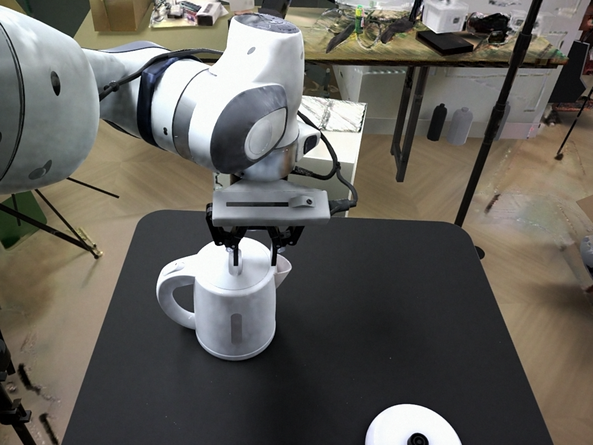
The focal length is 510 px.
**Question:** What's the length of the vector from point 246,265 to the white electric kettle near 226,304?
**Answer:** 6 cm

**Question:** How far into the scene is point 261,410, counting from the camera?
**Answer:** 75 cm

**Question:** How far away from the viewer does point 283,272 sit?
**Answer:** 76 cm

**Question:** What's the camera's distance to point 158,325?
**Answer:** 85 cm

**Question:** How much farther from the viewer is point 446,229 than point 246,265?
**Answer:** 34 cm

